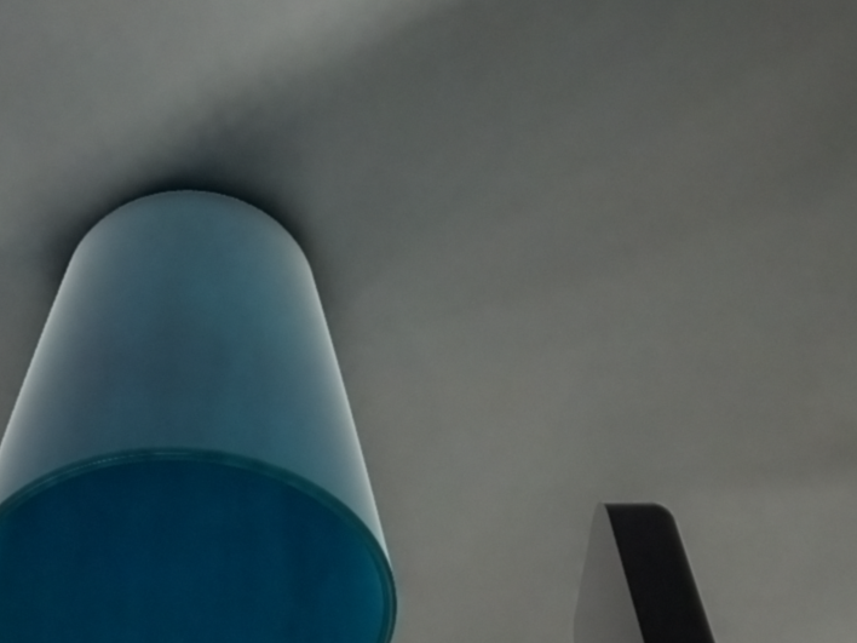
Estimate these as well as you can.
TCP to the blue cup at (114, 500) along tool axis	2.0 centimeters
the blue cup at (114, 500) offset from gripper (L/R)	1.7 centimeters left
